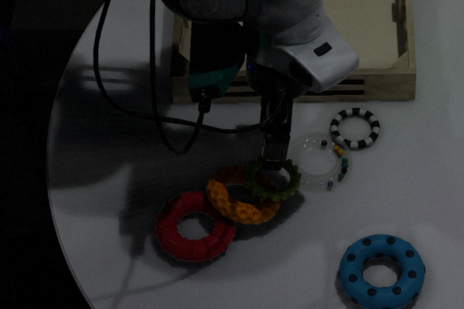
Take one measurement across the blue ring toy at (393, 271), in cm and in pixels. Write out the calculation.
Real span ≈ 9.8 cm
Edges: (338, 271), (425, 271)
Apparent span = 425 − 338 = 87 px
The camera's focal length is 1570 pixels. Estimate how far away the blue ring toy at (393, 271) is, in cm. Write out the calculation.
Depth = focal length × real span / apparent span = 1570 × 9.8 / 87 = 176.9 cm
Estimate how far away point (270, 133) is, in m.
1.73
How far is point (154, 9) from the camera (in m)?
1.53
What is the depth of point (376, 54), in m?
1.99
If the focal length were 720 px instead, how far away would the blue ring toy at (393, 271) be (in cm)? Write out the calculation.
Depth = focal length × real span / apparent span = 720 × 9.8 / 87 = 81.1 cm
